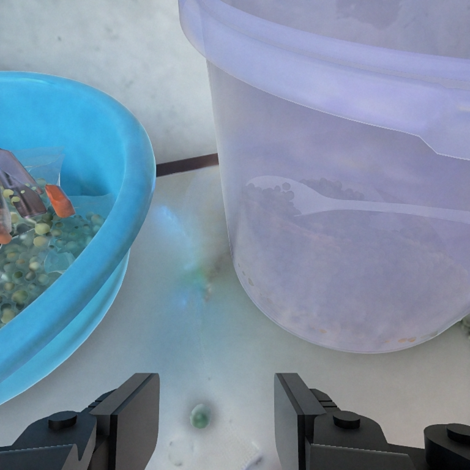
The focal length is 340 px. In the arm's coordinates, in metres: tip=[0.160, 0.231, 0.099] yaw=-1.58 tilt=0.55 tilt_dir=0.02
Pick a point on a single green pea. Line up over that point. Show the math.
Single green pea: at (196, 420)
Going straight down, the gripper lands at: (228, 456)
Error right in the image ≈ -0.016 m
Error up in the image ≈ 0.015 m
Image right, in the arm's axes = (cos(yaw), sin(yaw)) = (cos(-1.58), sin(-1.58)) = (-0.009, -1.000)
Image up, in the arm's axes = (-sin(yaw), cos(yaw)) = (1.000, -0.009)
Move = error right × image right + error up × image up = -0.016 × (-0.009, -1.000) + 0.015 × (1.000, -0.009) = (0.015, 0.016) m
Goal = tip + move = (0.160, 0.231) + (0.015, 0.016) = (0.175, 0.247) m
Distance to move = √(0.015² + 0.016²) = 0.022 m
Lined up already (within 0.02 m)? 0.022 ≥ 0.02, so no
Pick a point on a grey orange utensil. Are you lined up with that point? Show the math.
Grey orange utensil: at (15, 169)
Going straight down, the gripper lands at: (228, 456)
Error right in the image ≈ -0.139 m
Error up in the image ≈ 0.154 m
Image right, in the arm's axes = (cos(yaw), sin(yaw)) = (cos(-1.58), sin(-1.58)) = (-0.009, -1.000)
Image up, in the arm's axes = (-sin(yaw), cos(yaw)) = (1.000, -0.009)
Move = error right × image right + error up × image up = -0.139 × (-0.009, -1.000) + 0.154 × (1.000, -0.009) = (0.155, 0.138) m
Goal = tip + move = (0.160, 0.231) + (0.155, 0.138) = (0.315, 0.369) m
Distance to move = √(0.155² + 0.138²) = 0.208 m
Lined up (within 0.02 m)? 0.208 ≥ 0.02, so no
